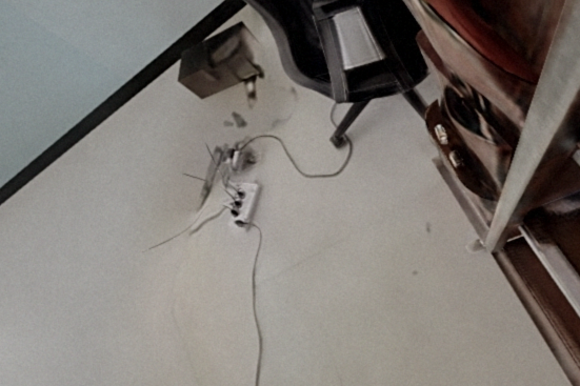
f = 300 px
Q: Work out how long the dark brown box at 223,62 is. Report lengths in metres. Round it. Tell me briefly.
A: Best guess, 0.5 m.
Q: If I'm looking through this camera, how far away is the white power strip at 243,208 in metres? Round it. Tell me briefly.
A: Around 1.3 m.
